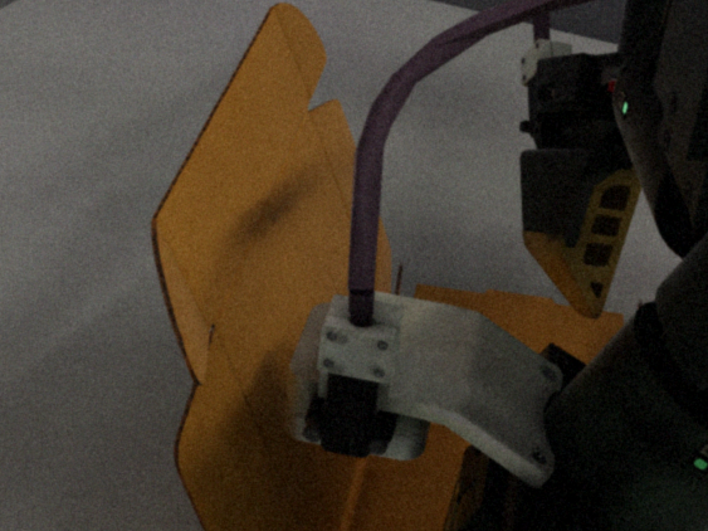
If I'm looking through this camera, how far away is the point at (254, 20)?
roughly 95.8 cm

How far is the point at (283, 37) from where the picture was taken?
roughly 52.2 cm

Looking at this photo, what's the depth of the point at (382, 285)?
roughly 58.5 cm

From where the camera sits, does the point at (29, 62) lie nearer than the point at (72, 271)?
nope

